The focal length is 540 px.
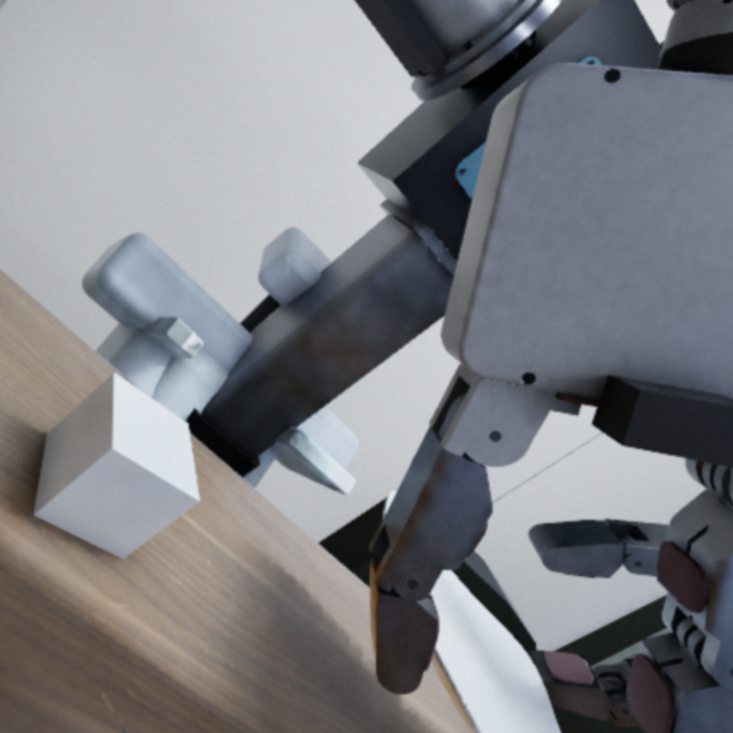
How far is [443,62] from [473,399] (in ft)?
1.72

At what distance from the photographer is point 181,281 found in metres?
0.71

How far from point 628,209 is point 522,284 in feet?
0.15

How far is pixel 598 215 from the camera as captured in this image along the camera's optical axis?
0.803 ft

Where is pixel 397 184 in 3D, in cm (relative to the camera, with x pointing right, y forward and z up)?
(1.3, 65.0, 21.5)

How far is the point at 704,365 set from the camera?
0.26 metres

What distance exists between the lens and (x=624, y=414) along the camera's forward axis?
0.24 m

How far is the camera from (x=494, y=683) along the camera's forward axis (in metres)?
0.46

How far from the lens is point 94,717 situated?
22.5 centimetres

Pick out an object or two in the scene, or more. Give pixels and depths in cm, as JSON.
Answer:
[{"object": "white plate", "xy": [490, 686], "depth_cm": 44.4}, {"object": "white cube", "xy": [110, 480], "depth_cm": 26.0}]

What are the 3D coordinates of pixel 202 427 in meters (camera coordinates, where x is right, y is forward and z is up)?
(-0.255, 0.743, -0.084)

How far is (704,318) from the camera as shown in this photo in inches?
10.18

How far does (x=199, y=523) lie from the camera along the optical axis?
400 mm

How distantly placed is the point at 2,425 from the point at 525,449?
276mm

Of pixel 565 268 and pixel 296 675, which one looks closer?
pixel 565 268

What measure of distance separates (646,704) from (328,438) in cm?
62.0
